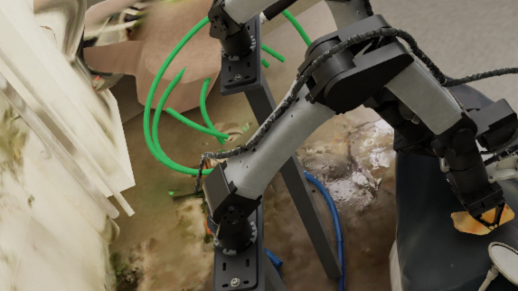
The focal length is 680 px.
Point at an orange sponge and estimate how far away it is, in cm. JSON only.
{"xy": [464, 220], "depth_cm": 122.5}
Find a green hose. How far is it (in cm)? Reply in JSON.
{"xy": [153, 150], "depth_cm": 249.3}
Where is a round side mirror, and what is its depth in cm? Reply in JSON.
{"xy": [499, 258], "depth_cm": 112.5}
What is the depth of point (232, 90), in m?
1.350
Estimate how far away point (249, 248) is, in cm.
111.1
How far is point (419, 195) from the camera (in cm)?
139.2
